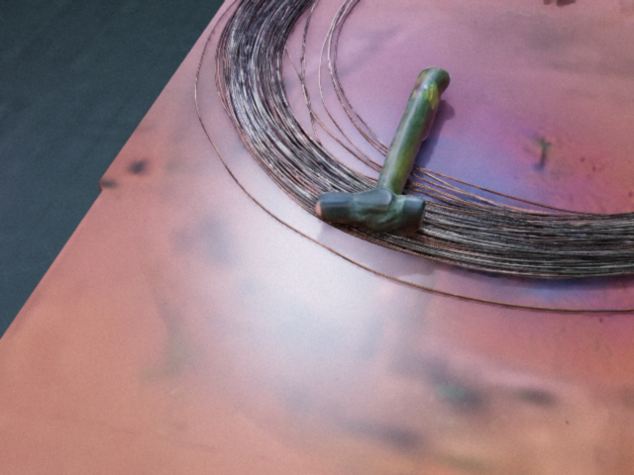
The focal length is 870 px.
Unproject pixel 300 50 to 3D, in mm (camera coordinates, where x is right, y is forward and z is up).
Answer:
(-16, 872, 186)

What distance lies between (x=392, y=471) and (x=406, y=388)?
6.2 cm

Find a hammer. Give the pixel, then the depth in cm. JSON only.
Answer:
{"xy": [403, 211], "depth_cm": 64.2}

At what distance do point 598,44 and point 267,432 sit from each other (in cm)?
53.4

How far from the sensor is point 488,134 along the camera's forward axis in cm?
75.8

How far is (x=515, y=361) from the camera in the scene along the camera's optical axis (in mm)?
578

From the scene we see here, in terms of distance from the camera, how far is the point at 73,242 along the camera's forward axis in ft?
2.24

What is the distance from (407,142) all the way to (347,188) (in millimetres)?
63

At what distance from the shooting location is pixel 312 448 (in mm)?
537

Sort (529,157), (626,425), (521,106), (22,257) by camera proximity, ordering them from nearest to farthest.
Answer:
(626,425) < (529,157) < (521,106) < (22,257)

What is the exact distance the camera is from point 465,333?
1.959ft

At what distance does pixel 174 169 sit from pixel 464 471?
364 mm

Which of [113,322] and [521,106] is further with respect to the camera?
[521,106]

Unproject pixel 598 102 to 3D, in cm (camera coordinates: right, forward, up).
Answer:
(25.3, 78.4, 12.1)

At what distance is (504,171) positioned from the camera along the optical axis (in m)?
0.72

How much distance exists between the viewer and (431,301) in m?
0.62

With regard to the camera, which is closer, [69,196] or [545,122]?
[545,122]

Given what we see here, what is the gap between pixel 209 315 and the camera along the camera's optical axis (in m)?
0.62
